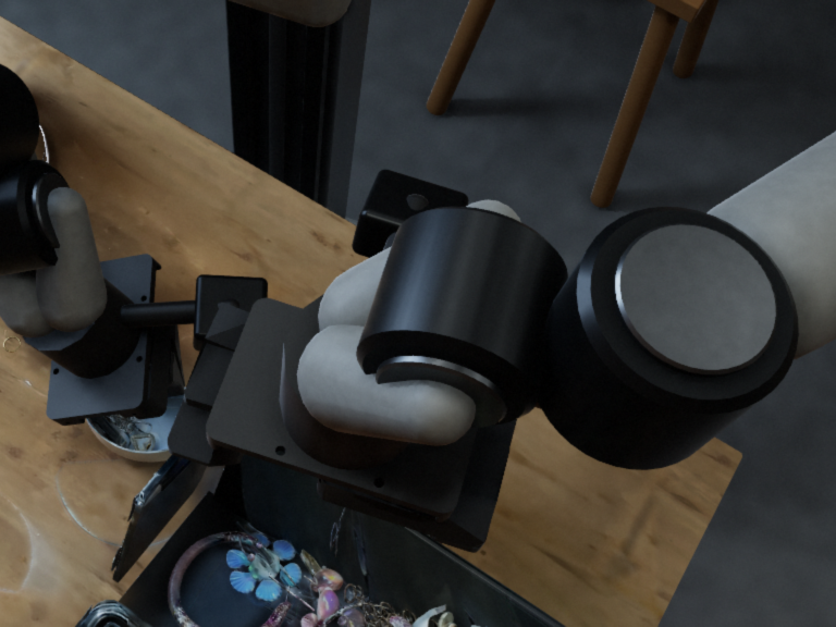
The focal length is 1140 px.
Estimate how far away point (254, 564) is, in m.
0.676
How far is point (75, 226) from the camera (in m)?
0.609
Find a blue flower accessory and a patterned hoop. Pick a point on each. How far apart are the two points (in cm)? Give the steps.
Blue flower accessory: pixel (240, 579), depth ~ 67.0 cm
Patterned hoop: pixel (177, 605), depth ~ 64.9 cm
Offset in the image plane ~ 3.5 cm
Depth offset = 67.0 - 64.9 = 2.1 cm
Total distance = sqrt(offset in the image plane**2 + depth offset**2) = sqrt(3.5**2 + 2.1**2) = 4.1 cm
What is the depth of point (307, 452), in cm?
43.9
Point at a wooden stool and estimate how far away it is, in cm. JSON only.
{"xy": [665, 12], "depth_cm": 142.5}
